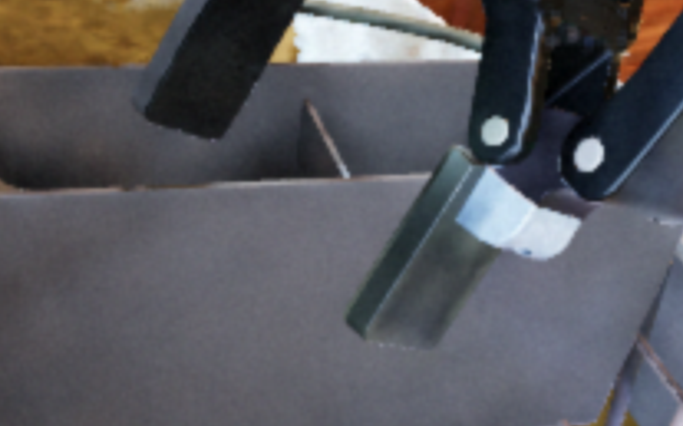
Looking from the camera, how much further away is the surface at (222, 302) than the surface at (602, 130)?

173mm

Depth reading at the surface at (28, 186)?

453mm

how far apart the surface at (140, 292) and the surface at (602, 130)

189mm

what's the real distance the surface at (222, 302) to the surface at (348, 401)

62mm

